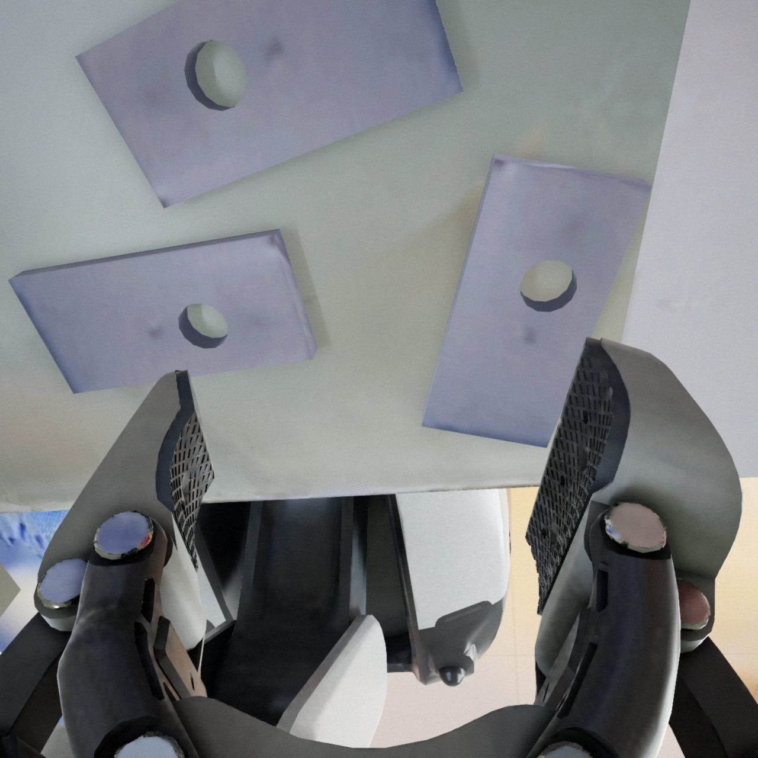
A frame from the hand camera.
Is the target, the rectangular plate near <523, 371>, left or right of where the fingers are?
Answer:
Right
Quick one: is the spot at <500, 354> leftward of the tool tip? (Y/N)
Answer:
N
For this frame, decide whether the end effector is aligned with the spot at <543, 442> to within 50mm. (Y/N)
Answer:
N
